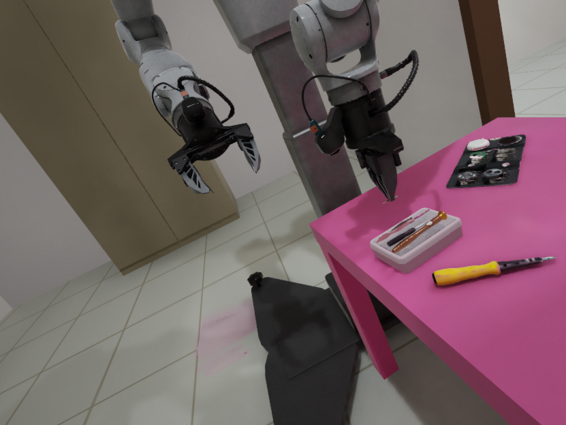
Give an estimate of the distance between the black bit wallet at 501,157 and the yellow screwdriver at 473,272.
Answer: Close to 32.2 cm.
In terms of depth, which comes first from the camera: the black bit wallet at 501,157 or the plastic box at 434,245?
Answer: Looks like the plastic box.
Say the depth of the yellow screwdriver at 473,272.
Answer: I'd estimate 35.0 cm.
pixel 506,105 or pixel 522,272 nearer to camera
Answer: Pixel 522,272 is in front.
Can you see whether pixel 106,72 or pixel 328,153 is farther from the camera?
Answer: pixel 106,72
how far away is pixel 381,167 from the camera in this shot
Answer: It's about 43.1 cm away.
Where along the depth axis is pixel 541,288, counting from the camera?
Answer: Depth: 31.2 cm.
